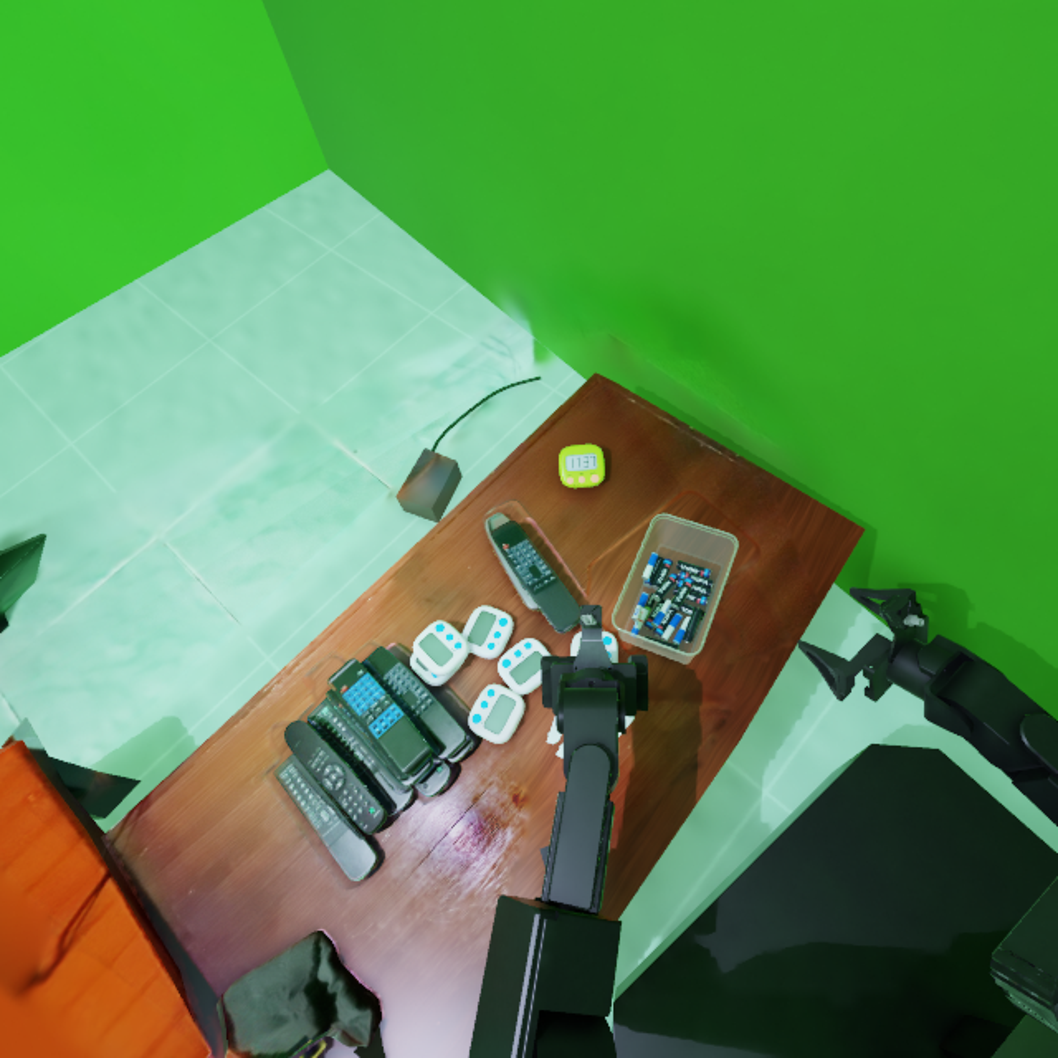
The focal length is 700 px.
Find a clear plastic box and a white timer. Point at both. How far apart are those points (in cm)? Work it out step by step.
Clear plastic box: at (660, 533), depth ≈ 105.5 cm
White timer: at (528, 663), depth ≈ 99.3 cm
Difference across the image ≈ 27.2 cm
Depth difference = 105.5 − 99.3 = 6.2 cm
Total distance = √(difference across the image² + depth difference²) = √(27.2² + 6.2²) = 27.9 cm
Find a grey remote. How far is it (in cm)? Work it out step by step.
Position in the image: (334, 819)
Opposite edges: (281, 764), (368, 872)
Size in the image = √((368 − 281)² + (872 − 764)²) = 139 px
Real size ≈ 19.2 cm
Distance from the camera = focal length × real size ÷ size in the image = 700 × 19.2 ÷ 139 = 96.7 cm
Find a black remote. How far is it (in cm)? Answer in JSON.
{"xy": [521, 557], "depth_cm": 105.2}
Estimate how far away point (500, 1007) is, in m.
0.625
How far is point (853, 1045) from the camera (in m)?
0.815
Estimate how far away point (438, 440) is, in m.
1.620
